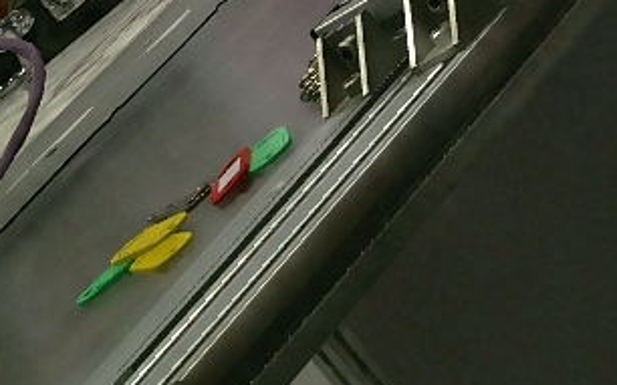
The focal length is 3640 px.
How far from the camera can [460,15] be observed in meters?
1.34

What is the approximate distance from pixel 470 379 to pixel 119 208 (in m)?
1.64

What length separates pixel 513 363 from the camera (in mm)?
3221

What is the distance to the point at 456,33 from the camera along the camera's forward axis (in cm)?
133.5

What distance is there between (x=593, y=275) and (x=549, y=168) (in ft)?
0.35

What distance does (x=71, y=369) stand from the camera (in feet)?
4.35

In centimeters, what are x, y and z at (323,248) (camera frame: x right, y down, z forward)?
(0.5, 1.9, 125.0)

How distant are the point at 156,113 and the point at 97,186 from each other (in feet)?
0.26

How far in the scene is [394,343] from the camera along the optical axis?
313.9 cm

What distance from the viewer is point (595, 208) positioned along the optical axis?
336.0 centimetres

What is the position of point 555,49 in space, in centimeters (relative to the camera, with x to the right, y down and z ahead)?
(9.2, -5.3, 135.7)

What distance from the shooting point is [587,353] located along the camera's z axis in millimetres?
3286

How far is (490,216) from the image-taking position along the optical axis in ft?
10.72

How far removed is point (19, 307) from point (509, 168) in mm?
1801

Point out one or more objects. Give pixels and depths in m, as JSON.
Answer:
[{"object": "yellow tag", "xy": [172, 242], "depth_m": 1.382}, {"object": "green tag", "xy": [267, 150], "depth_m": 1.409}, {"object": "red tag", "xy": [232, 170], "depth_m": 1.417}]

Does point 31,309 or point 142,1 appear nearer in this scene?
point 31,309

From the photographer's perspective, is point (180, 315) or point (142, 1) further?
point (142, 1)

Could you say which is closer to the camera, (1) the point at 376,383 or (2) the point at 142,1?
(2) the point at 142,1
